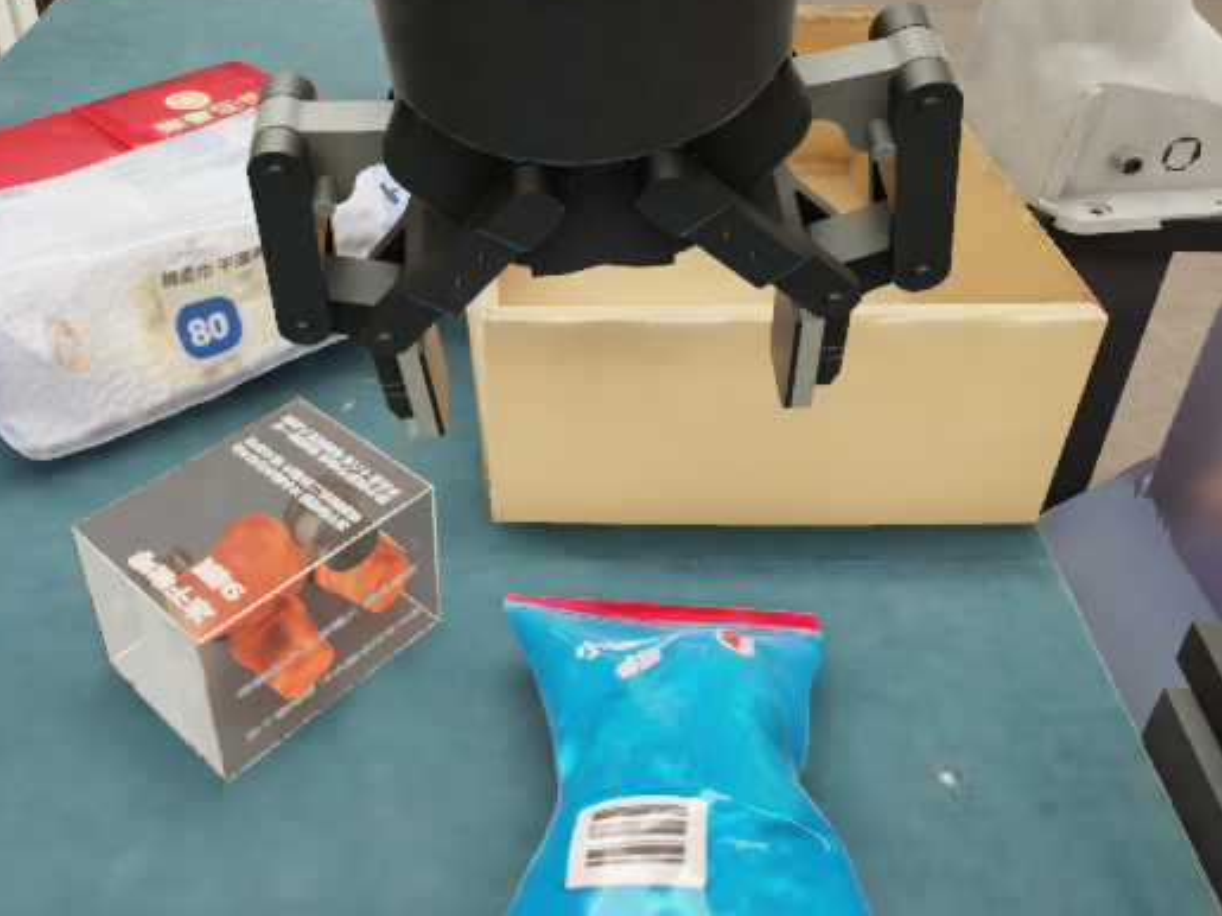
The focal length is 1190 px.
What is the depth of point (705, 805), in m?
0.36
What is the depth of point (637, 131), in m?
0.19
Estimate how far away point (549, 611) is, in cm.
46.2
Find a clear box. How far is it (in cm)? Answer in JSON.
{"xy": [228, 584], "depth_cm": 41.8}
